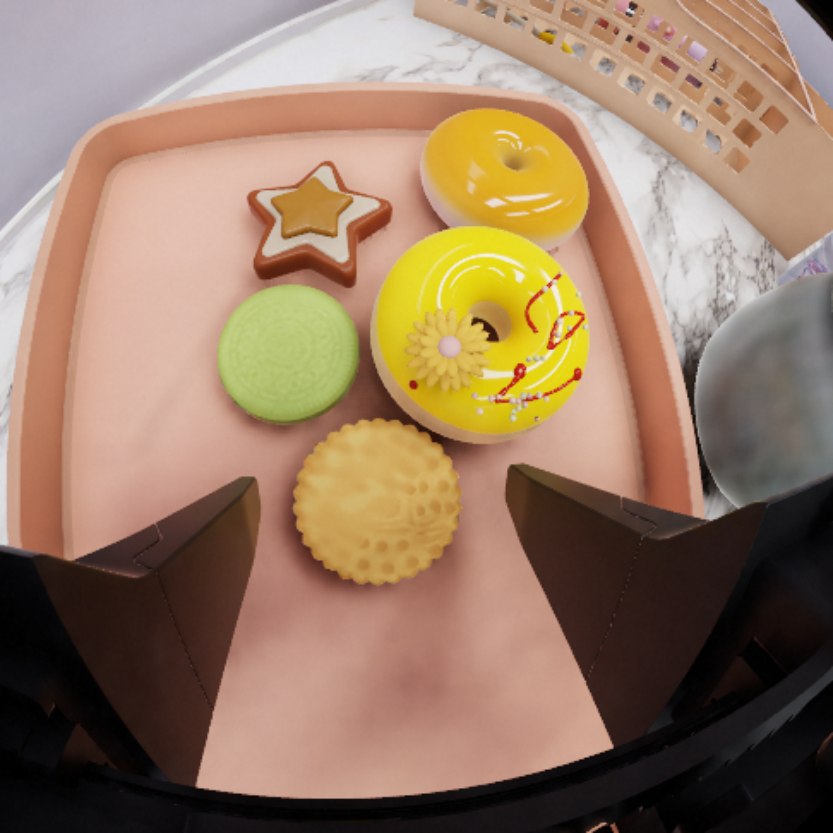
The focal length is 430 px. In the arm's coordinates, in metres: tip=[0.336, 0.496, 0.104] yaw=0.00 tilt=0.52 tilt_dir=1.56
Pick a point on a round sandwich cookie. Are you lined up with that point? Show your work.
Round sandwich cookie: at (403, 487)
Going straight down, the gripper lands at: (382, 493)
Gap right in the image ≈ 0.006 m
Gap up in the image ≈ 0.001 m
Image right, in the arm's axes = (cos(yaw), sin(yaw)) = (cos(0.00), sin(0.00)) = (1.000, 0.000)
Image up, in the arm's axes = (-sin(yaw), cos(yaw)) = (0.000, 1.000)
Move = gap right * image right + gap up * image up = 0.006 * (1.000, 0.000) + 0.001 * (0.000, 1.000) = (0.006, 0.001) m
Target = tip + move = (0.336, 0.496) + (0.006, 0.001) = (0.342, 0.497) m
Length of the move = sqrt(0.006^2 + 0.001^2) = 0.006 m
Lined up (within 0.02 m)? 0.006 < 0.02, so yes
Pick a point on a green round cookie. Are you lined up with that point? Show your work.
Green round cookie: at (290, 357)
Going straight down, the gripper lands at: (382, 493)
Gap right in the image ≈ -0.026 m
Gap up in the image ≈ 0.042 m
Image right, in the arm's axes = (cos(yaw), sin(yaw)) = (cos(0.00), sin(0.00)) = (1.000, 0.000)
Image up, in the arm's axes = (-sin(yaw), cos(yaw)) = (0.000, 1.000)
Move = gap right * image right + gap up * image up = -0.026 * (1.000, 0.000) + 0.042 * (0.000, 1.000) = (-0.026, 0.042) m
Target = tip + move = (0.336, 0.496) + (-0.026, 0.042) = (0.310, 0.538) m
Length of the move = sqrt((-0.026)^2 + 0.042^2) = 0.049 m
Lined up (within 0.02 m)? 0.049 >= 0.02, so no
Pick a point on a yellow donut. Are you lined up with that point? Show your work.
Yellow donut: at (540, 374)
Going straight down, the gripper lands at: (382, 493)
Gap right in the image ≈ 0.042 m
Gap up in the image ≈ 0.027 m
Image right, in the arm's axes = (cos(yaw), sin(yaw)) = (cos(0.00), sin(0.00)) = (1.000, 0.000)
Image up, in the arm's axes = (-sin(yaw), cos(yaw)) = (0.000, 1.000)
Move = gap right * image right + gap up * image up = 0.042 * (1.000, 0.000) + 0.027 * (0.000, 1.000) = (0.042, 0.027) m
Target = tip + move = (0.336, 0.496) + (0.042, 0.027) = (0.378, 0.523) m
Length of the move = sqrt(0.042^2 + 0.027^2) = 0.050 m
Lined up (within 0.02 m)? 0.050 >= 0.02, so no
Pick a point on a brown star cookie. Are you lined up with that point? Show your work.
Brown star cookie: at (319, 203)
Going straight down, the gripper lands at: (382, 493)
Gap right in the image ≈ -0.016 m
Gap up in the image ≈ 0.095 m
Image right, in the arm's axes = (cos(yaw), sin(yaw)) = (cos(0.00), sin(0.00)) = (1.000, 0.000)
Image up, in the arm's axes = (-sin(yaw), cos(yaw)) = (0.000, 1.000)
Move = gap right * image right + gap up * image up = -0.016 * (1.000, 0.000) + 0.095 * (0.000, 1.000) = (-0.016, 0.095) m
Target = tip + move = (0.336, 0.496) + (-0.016, 0.095) = (0.320, 0.591) m
Length of the move = sqrt((-0.016)^2 + 0.095^2) = 0.096 m
Lined up (within 0.02 m)? 0.096 >= 0.02, so no
